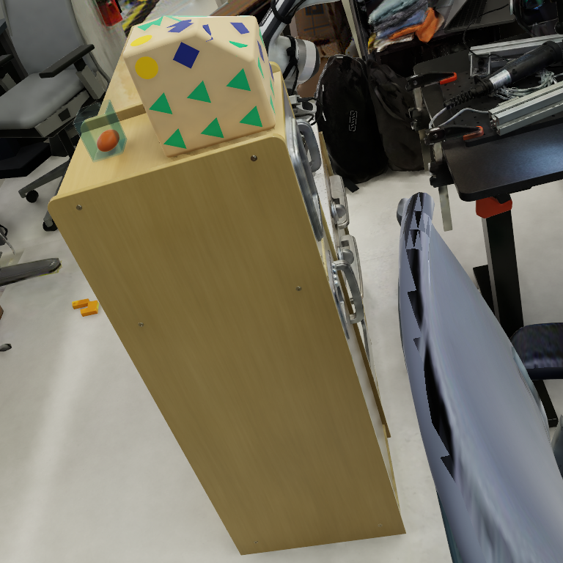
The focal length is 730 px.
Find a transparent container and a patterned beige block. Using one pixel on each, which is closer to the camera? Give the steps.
Transparent container: pixel (93, 132), depth: about 119.5 cm
Patterned beige block: pixel (171, 61), depth: about 103.9 cm
Comparison: 103.9 < 119.5
Closer to the camera: patterned beige block
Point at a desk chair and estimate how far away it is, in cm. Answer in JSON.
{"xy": [60, 78], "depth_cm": 326.3}
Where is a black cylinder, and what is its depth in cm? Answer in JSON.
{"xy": [543, 55], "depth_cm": 146.7}
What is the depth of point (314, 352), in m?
1.291
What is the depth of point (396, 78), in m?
2.494
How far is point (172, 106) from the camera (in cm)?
108.3
